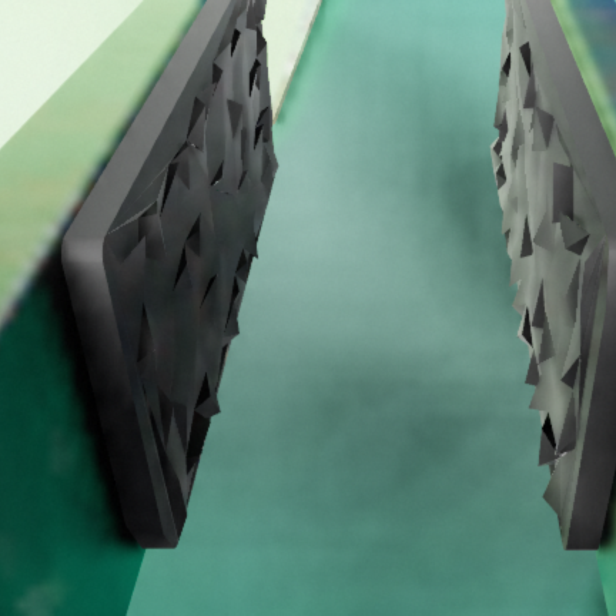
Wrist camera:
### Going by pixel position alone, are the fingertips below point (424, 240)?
no

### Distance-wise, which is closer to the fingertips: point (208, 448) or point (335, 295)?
point (335, 295)

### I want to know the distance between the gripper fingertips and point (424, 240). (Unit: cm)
roughly 5.8 cm

